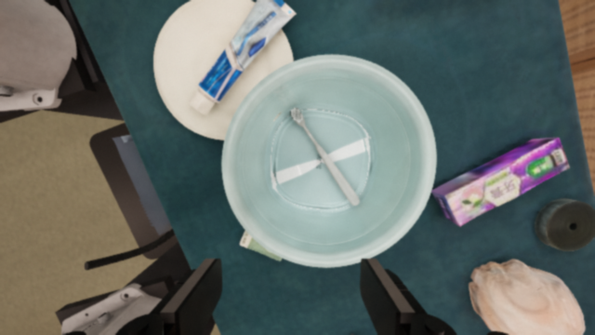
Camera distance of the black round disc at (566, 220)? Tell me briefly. 32.9cm.
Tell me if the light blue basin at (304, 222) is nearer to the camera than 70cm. yes
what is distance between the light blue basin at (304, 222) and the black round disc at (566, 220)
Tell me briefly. 43.3cm
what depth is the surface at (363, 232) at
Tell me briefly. 28.0cm or so.
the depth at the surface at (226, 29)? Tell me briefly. 30.5cm from the camera.
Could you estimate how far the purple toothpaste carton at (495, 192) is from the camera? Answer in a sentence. It's 30.1cm away.
